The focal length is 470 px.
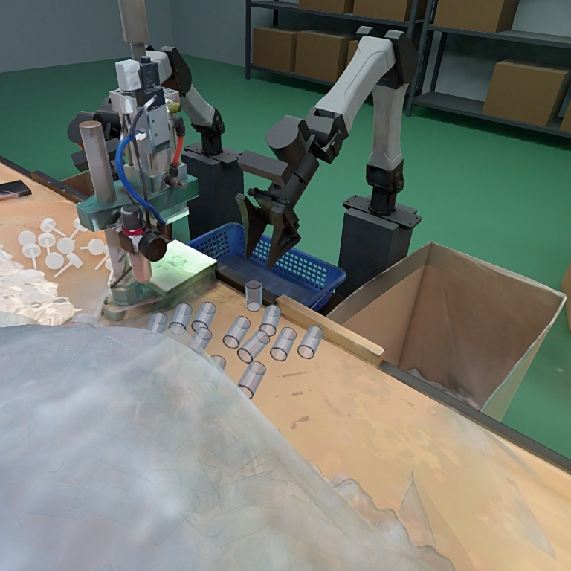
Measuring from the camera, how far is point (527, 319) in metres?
1.14

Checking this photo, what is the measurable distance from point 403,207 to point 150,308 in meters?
0.72

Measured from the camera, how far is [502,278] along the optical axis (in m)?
1.15

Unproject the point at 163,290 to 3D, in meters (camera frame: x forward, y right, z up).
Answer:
(0.846, -0.222, -0.009)

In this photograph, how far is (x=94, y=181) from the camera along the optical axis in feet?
2.31

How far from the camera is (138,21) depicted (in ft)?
2.12

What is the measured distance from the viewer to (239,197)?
0.79 meters

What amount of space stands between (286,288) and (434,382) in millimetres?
542

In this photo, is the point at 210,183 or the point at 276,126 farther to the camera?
the point at 210,183

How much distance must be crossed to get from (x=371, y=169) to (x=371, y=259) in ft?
0.77

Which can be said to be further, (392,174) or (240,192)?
(240,192)

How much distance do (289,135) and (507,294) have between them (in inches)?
28.62

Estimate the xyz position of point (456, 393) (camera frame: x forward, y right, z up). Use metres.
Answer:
(1.375, 0.506, -0.320)

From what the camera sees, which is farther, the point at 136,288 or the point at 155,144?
the point at 136,288

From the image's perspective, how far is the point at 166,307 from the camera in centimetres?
86.8

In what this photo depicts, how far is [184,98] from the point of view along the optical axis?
47.27 inches

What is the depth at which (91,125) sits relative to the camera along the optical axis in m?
0.66
